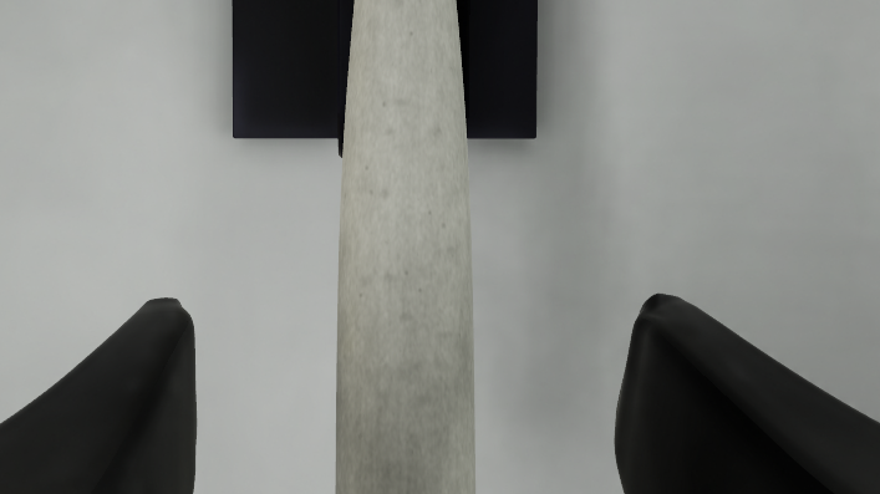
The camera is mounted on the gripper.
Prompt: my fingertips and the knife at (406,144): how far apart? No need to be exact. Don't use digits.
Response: Three centimetres.

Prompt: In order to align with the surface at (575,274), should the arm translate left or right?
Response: Right.

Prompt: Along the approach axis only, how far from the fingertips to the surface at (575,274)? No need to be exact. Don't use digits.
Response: Fifteen centimetres.

